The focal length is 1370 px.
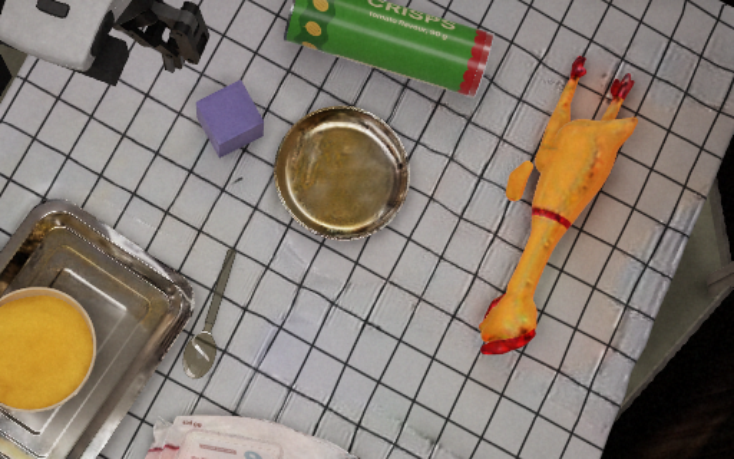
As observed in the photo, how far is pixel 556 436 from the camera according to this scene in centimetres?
137.7

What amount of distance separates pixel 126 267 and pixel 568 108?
1.588 feet

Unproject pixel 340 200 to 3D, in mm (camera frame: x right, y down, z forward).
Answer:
(-27, -30, 1408)

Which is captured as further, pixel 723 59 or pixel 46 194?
pixel 723 59

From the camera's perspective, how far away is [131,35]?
1017 mm

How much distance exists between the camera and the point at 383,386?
54.02 inches

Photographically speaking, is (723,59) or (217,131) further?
(723,59)

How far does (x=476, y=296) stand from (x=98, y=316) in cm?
38.1

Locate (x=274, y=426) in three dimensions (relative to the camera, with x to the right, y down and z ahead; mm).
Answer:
(-90, 192, 1335)

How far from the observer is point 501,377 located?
1.384 metres

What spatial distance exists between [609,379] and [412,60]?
14.98 inches

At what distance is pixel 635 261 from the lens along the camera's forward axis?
1422mm

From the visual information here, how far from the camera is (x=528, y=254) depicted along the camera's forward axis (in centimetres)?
137.8

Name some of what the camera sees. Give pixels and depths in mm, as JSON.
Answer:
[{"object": "orange rubber chicken", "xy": [503, 329], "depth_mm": 1358}, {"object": "clear grey spoon", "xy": [205, 355], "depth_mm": 1361}, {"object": "silver round plate", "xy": [357, 165], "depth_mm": 1417}, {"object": "purple cube", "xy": [218, 118], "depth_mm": 1362}]

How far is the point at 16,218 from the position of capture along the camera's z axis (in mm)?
1376

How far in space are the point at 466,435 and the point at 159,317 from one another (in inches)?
12.91

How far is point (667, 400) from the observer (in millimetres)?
1803
